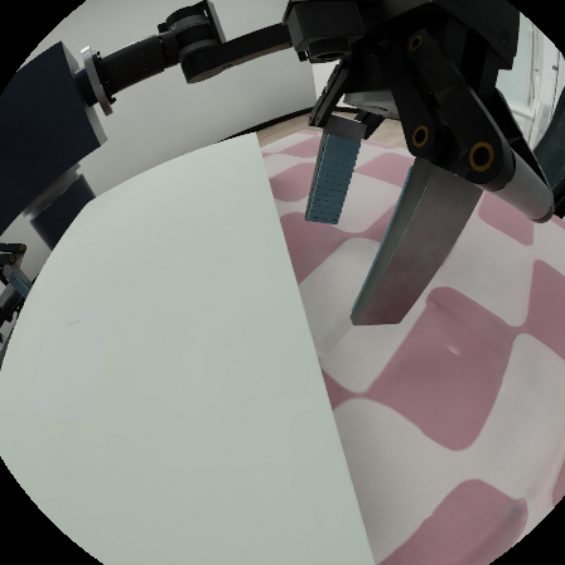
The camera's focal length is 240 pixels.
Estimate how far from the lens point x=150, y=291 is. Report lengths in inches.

3.7

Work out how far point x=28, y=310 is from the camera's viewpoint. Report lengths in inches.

4.5

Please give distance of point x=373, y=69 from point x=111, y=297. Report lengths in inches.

6.2

